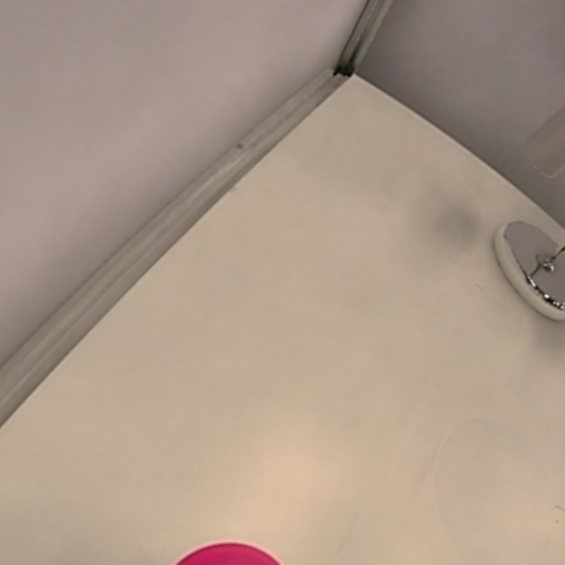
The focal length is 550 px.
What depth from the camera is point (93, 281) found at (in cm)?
47.1

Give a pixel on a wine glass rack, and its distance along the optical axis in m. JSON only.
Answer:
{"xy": [550, 291], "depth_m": 0.658}

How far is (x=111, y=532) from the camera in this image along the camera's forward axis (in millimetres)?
327

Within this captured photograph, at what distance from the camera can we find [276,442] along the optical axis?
41.6 cm

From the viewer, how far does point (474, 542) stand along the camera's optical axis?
1.414ft

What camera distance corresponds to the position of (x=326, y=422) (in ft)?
1.456

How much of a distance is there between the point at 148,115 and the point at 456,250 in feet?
1.361

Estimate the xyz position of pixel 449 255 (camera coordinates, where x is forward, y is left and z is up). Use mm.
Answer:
(646, -202, 37)

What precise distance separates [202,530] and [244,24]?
42.1cm

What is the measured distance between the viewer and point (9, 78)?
9.03 inches

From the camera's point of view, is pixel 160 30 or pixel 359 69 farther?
pixel 359 69

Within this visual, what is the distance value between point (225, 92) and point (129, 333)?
262 mm

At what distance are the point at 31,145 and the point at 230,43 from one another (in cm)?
24.2

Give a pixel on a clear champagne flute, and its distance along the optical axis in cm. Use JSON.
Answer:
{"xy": [562, 145], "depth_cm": 55.6}

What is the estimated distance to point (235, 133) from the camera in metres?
0.649

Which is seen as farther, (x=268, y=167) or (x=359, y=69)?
(x=359, y=69)

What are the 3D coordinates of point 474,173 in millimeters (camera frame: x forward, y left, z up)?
(800, -295, 171)

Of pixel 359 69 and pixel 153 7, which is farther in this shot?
pixel 359 69

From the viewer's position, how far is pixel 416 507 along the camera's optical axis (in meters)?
0.429
